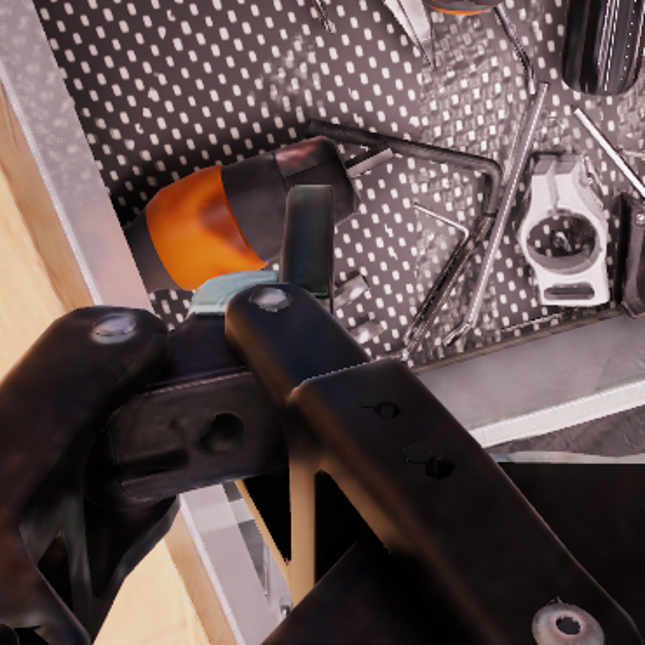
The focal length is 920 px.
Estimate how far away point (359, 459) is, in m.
0.080
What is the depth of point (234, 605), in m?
0.249
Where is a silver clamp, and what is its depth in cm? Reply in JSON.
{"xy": [546, 192], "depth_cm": 30.8}
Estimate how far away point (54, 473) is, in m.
0.085
